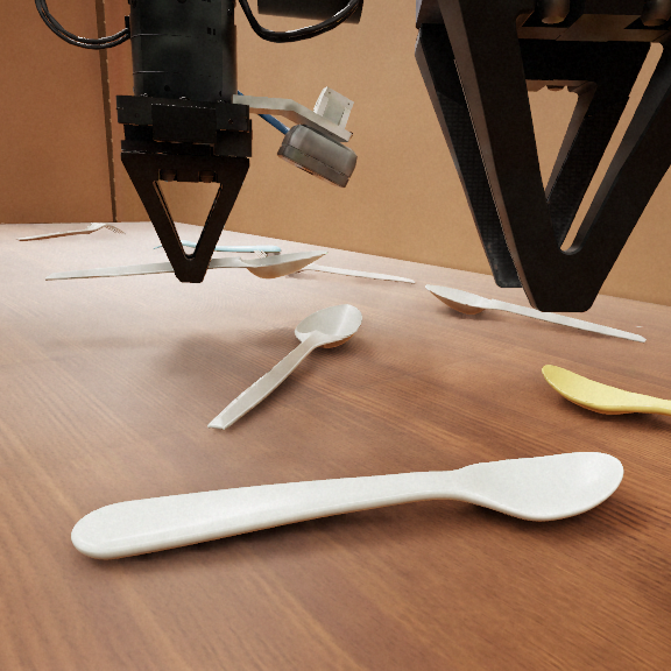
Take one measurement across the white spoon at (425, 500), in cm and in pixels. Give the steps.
Physical span ≈ 15.6 cm
Opposite edges: (71, 538), (622, 480)
Span in pixels = √((622 - 71)² + (538 - 480)²) = 554 px
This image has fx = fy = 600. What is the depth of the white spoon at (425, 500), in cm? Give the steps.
Distance from the camera = focal length × physical span / span in pixels = 600 × 15.6 / 554 = 16.9 cm
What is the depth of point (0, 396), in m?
0.26
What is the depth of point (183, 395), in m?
0.27
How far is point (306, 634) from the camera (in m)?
0.13
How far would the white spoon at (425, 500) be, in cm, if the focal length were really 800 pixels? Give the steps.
Distance from the camera = focal length × physical span / span in pixels = 800 × 15.6 / 554 = 22.5 cm
